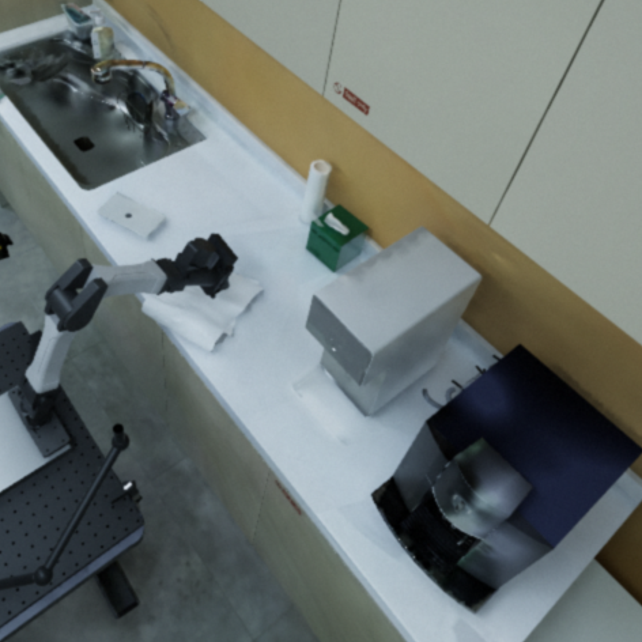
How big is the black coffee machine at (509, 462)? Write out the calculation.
Real size ≈ 47.0 cm
Opposite edges: (416, 564), (576, 391)
Size in the image = √((576 - 416)² + (564 - 391)²) = 236 px
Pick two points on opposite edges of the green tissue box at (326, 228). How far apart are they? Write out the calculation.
Real size ≈ 19.6 cm
Opposite edges: (307, 212), (357, 255)
Size in the image = √((357 - 307)² + (255 - 212)²) = 66 px
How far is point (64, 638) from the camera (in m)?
1.962
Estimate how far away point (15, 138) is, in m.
2.197
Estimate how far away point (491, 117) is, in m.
0.981
